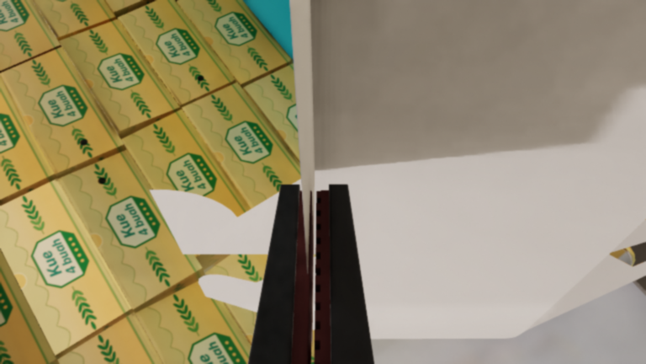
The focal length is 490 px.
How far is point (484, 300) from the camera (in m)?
0.285
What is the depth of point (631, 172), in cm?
18.0
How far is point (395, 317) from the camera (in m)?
0.308
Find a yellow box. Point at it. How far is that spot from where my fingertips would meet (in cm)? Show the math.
Where the fingertips would meet: at (314, 223), depth ≈ 12.5 cm
Yellow box: at (234, 146), depth ≈ 48.9 cm
Forward = object depth − fingertip depth = 48.9 − 12.5 = 36.4 cm
Right of the fingertips ≈ -8.7 cm
Down from the fingertips ≈ -4.6 cm
Total distance = √(forward² + right² + down²) = √(36.4² + (-8.7)² + (-4.6)²) = 37.7 cm
